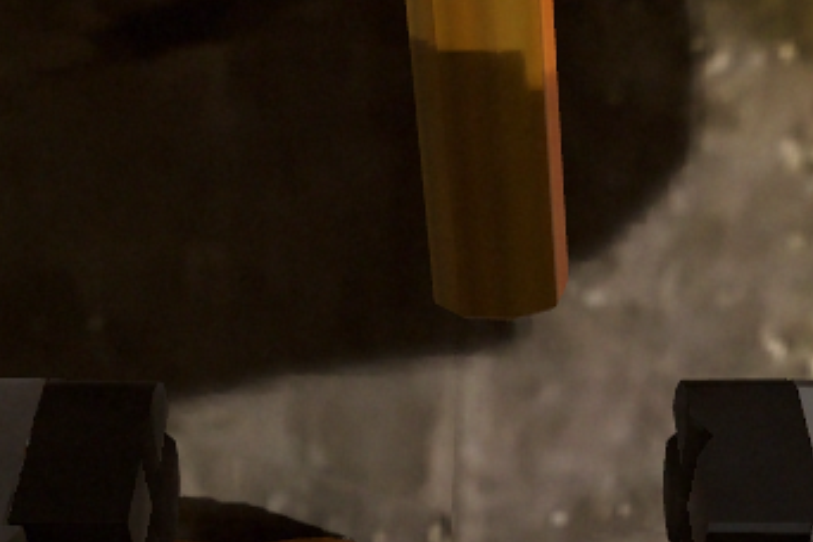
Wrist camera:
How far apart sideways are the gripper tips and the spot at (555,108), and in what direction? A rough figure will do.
Right 2 centimeters.
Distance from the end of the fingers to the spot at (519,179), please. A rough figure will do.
Roughly 9 centimeters.
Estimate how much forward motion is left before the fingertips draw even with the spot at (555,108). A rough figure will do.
Roughly 9 centimeters.
